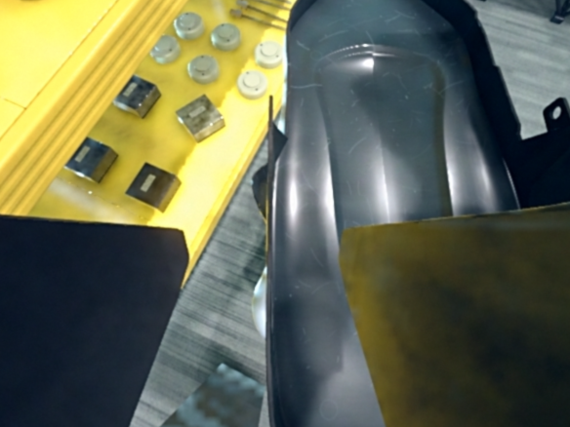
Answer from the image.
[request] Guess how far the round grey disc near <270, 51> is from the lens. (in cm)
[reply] The camera is 91 centimetres from the round grey disc near <270, 51>.
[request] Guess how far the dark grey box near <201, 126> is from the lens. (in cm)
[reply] The camera is 82 centimetres from the dark grey box near <201, 126>.
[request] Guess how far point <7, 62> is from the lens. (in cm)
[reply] The camera is 26 centimetres from point <7, 62>.
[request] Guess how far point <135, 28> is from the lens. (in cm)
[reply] The camera is 30 centimetres from point <135, 28>.
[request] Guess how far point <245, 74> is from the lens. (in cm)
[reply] The camera is 89 centimetres from point <245, 74>.
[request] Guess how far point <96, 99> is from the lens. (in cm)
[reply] The camera is 29 centimetres from point <96, 99>.
